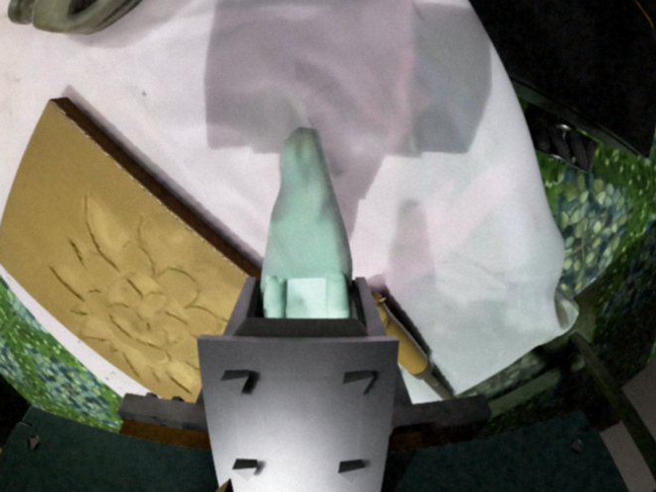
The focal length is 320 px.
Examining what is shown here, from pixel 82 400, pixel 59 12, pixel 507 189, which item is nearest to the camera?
pixel 59 12

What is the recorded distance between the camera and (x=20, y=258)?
17.8cm

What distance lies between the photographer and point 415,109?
0.567ft

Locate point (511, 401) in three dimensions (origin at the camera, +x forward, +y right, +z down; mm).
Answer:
(892, 650, 536)

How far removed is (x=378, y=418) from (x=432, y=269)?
194mm

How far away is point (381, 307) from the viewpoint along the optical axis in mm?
207

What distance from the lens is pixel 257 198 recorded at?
0.193 metres

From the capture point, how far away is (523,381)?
3.372 ft

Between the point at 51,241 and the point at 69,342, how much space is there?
5.69 inches

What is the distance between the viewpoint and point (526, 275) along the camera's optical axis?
23.0 cm

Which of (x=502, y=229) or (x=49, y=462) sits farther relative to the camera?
(x=502, y=229)

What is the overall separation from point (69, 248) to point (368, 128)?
223 mm

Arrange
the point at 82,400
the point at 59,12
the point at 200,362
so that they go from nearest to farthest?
the point at 200,362
the point at 59,12
the point at 82,400

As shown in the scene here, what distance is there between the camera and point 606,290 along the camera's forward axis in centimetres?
85.6

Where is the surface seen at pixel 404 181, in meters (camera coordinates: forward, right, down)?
(0.193, 0.048, -0.040)

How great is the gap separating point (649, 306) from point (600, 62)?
1.379m

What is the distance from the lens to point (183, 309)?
20.3cm

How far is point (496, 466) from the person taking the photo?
0.161 ft

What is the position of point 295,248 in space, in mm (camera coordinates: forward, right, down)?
(121, -12, 1)

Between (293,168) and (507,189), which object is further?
(507,189)

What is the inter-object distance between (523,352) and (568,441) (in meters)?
0.273

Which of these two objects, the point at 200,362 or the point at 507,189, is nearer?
the point at 200,362

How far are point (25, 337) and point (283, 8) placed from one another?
4.939 feet
